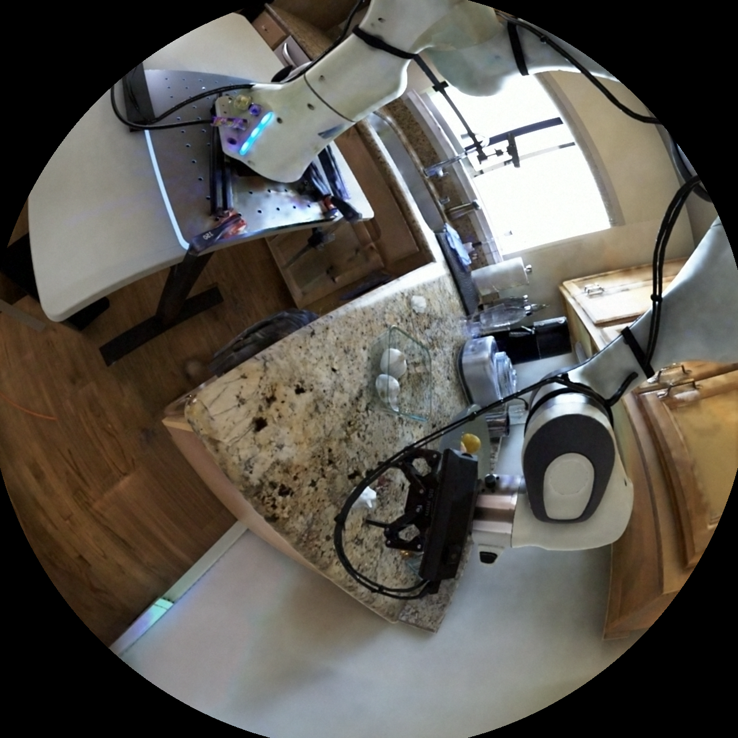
Query: Camera-to-black ribbed drying mat @ (x=469, y=288) range?
Result: It's 45.6 inches away.
Query: Camera-to-wooden cabinet door @ (x=626, y=301) range?
Result: It's 24.2 inches away.
Query: Camera-to-spot at (x=74, y=390) range?
Result: It's 21.5 inches away.
Query: Camera-to-clear container @ (x=418, y=400) range?
Result: It's 21.3 inches away.
Query: Camera-to-paper towel roll @ (x=513, y=277) range?
Result: It's 45.2 inches away.
Query: Camera-to-spot at (x=584, y=531) range?
Result: It's 6.1 inches away.
Query: Which is at less depth: the spot at (x=459, y=512) or the spot at (x=477, y=366)?
Result: The spot at (x=459, y=512) is closer.
Query: So how far is the clear container @ (x=418, y=400) from the paper towel roll @ (x=513, y=277)?
Result: Close to 40.5 inches.
